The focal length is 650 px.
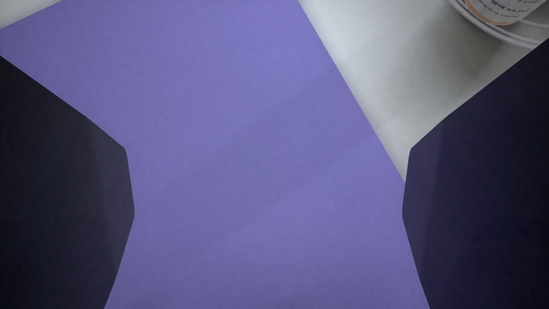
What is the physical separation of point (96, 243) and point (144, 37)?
133mm

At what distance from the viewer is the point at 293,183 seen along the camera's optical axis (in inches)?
7.74

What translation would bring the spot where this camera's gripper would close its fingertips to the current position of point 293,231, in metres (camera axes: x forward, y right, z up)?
(0.102, 0.007, -0.020)

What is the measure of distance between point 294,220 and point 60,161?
0.443ft

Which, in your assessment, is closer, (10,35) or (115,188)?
(115,188)

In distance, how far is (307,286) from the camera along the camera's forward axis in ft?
0.632

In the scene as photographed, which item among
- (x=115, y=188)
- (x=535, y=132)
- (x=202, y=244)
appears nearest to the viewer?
(x=535, y=132)

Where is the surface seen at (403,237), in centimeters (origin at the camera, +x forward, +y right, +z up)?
(19.7, 3.9, -2.5)

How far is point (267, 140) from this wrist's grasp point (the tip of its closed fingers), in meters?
0.105

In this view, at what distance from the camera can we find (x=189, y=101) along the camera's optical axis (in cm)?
19.8

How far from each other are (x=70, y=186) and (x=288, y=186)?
0.132 metres

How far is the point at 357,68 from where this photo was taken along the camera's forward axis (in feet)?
0.676

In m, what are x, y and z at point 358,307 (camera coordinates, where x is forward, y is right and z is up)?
(0.193, 0.025, -0.046)

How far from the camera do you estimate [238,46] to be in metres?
0.202

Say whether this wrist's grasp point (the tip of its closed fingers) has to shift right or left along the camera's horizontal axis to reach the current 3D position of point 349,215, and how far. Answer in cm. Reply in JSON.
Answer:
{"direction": "right", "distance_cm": 2.4}

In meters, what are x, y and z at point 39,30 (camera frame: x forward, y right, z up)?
(0.198, -0.072, 0.038)

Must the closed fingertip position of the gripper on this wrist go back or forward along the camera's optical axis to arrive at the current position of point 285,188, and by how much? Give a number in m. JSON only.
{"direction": "forward", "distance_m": 0.103}

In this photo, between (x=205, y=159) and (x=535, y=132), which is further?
(x=205, y=159)

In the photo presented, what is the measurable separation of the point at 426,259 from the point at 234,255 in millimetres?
117

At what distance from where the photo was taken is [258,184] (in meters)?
0.196

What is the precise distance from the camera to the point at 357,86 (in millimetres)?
205

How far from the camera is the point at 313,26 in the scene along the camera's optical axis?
0.207m

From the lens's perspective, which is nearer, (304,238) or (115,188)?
(115,188)

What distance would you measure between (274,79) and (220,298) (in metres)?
0.068

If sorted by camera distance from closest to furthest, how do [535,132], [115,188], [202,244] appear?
1. [535,132]
2. [115,188]
3. [202,244]

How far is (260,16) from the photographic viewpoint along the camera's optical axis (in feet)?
0.668

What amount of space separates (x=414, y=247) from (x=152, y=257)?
0.118m
